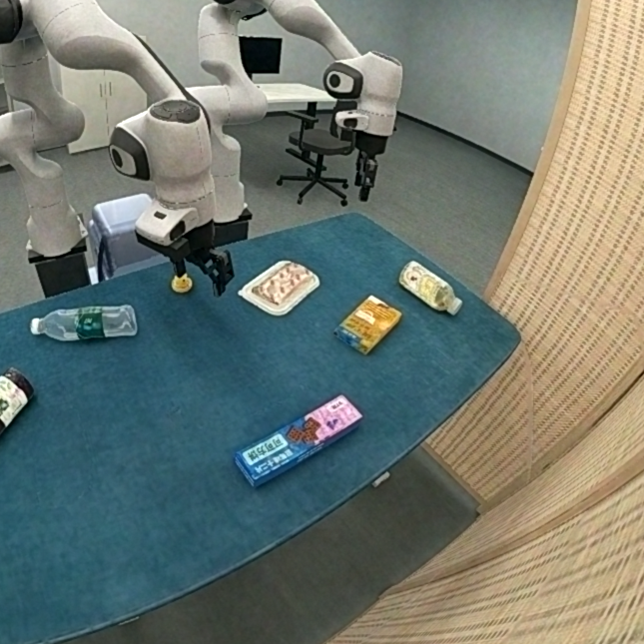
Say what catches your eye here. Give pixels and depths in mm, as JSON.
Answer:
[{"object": "clear water bottle", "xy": [114, 316], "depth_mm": 664}, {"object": "pale yellow drink bottle", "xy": [410, 277], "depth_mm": 950}]

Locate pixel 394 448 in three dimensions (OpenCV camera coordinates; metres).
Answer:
(0.132, 0.222, 0.647)

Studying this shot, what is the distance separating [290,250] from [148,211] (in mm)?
561

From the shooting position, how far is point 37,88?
1.742ft

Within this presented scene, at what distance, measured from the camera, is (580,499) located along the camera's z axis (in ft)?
1.480

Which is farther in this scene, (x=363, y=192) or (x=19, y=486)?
(x=363, y=192)

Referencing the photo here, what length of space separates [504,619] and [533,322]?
77.8 cm

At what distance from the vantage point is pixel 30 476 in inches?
17.74

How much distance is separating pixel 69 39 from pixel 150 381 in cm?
60.0

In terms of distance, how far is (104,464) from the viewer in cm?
51.0

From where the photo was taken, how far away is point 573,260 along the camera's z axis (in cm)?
79.6

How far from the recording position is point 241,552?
0.472m

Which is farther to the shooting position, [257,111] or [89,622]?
[257,111]

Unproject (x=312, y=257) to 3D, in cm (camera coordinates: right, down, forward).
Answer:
(-2.6, -17.5, 102.6)

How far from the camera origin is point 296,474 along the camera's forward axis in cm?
58.1

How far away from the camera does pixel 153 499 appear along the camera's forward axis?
1.625 ft

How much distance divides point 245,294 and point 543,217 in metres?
0.751

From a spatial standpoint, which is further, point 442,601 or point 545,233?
point 545,233
